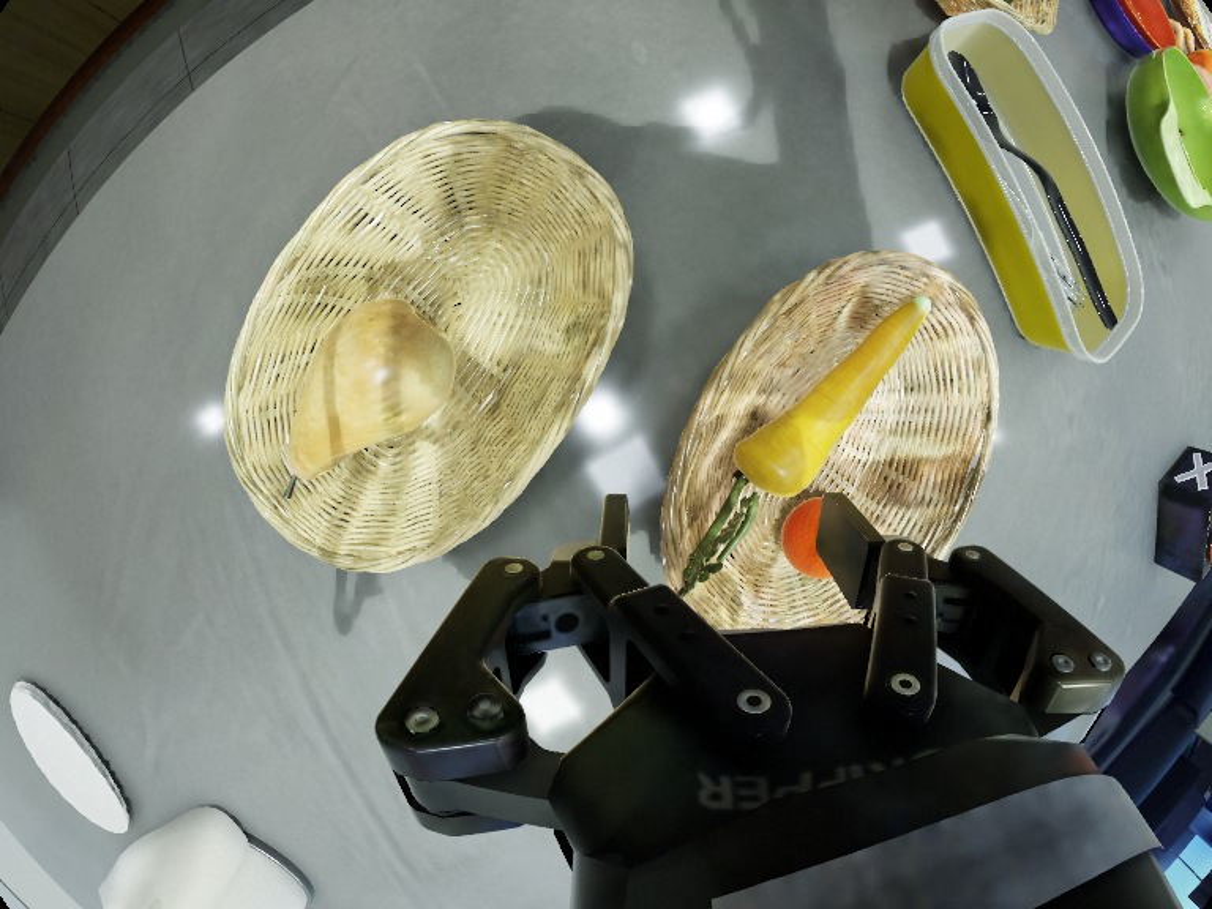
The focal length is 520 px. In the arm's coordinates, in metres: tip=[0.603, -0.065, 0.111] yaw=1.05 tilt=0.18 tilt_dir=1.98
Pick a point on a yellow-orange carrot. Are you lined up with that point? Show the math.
Yellow-orange carrot: at (837, 401)
Going straight down, the gripper lands at: (684, 471)
Error right in the image: about 0.081 m
Error up in the image: about 0.032 m
Image right, in the arm's axes = (cos(yaw), sin(yaw)) = (cos(1.05), sin(1.05)) = (0.498, 0.867)
Image up, in the arm's axes = (-sin(yaw), cos(yaw)) = (-0.867, 0.498)
Move = error right * image right + error up * image up = 0.081 * (0.498, 0.867) + 0.032 * (-0.867, 0.498) = (0.013, 0.086) m
Target = tip + move = (0.603, -0.065) + (0.013, 0.086) = (0.616, 0.021) m
Distance to move = sqrt(0.013^2 + 0.086^2) = 0.087 m
Lined up (within 0.02 m)? 0.087 >= 0.02, so no
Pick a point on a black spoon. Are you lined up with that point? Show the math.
Black spoon: at (1067, 220)
Going straight down, the gripper lands at: (684, 471)
Error right in the image: about 0.284 m
Error up in the image: about 0.165 m
Image right, in the arm's axes = (cos(yaw), sin(yaw)) = (cos(1.05), sin(1.05)) = (0.498, 0.867)
Image up, in the arm's axes = (-sin(yaw), cos(yaw)) = (-0.867, 0.498)
Move = error right * image right + error up * image up = 0.284 * (0.498, 0.867) + 0.165 * (-0.867, 0.498) = (-0.002, 0.328) m
Target = tip + move = (0.603, -0.065) + (-0.002, 0.328) = (0.601, 0.263) m
Distance to move = sqrt((-0.002)^2 + 0.328^2) = 0.328 m
Lined up (within 0.02 m)? 0.328 >= 0.02, so no
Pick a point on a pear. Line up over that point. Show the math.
Pear: at (398, 360)
Going straight down, the gripper lands at: (684, 471)
Error right in the image: about -0.122 m
Error up in the image: about 0.052 m
Image right, in the arm's axes = (cos(yaw), sin(yaw)) = (cos(1.05), sin(1.05)) = (0.498, 0.867)
Image up, in the arm's axes = (-sin(yaw), cos(yaw)) = (-0.867, 0.498)
Move = error right * image right + error up * image up = -0.122 * (0.498, 0.867) + 0.052 * (-0.867, 0.498) = (-0.106, -0.080) m
Target = tip + move = (0.603, -0.065) + (-0.106, -0.080) = (0.497, -0.145) m
Distance to move = sqrt((-0.106)^2 + (-0.080)^2) = 0.133 m
Lined up before the move (within 0.02 m)? 0.133 >= 0.02, so no
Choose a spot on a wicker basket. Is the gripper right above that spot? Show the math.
Wicker basket: at (576, 359)
Going straight down, the gripper lands at: (684, 471)
Error right in the image: about -0.047 m
Error up in the image: about 0.050 m
Image right, in the arm's axes = (cos(yaw), sin(yaw)) = (cos(1.05), sin(1.05)) = (0.498, 0.867)
Image up, in the arm's axes = (-sin(yaw), cos(yaw)) = (-0.867, 0.498)
Move = error right * image right + error up * image up = -0.047 * (0.498, 0.867) + 0.050 * (-0.867, 0.498) = (-0.067, -0.016) m
Target = tip + move = (0.603, -0.065) + (-0.067, -0.016) = (0.536, -0.081) m
Distance to move = sqrt((-0.067)^2 + (-0.016)^2) = 0.069 m
Lined up (within 0.02 m)? 0.069 >= 0.02, so no
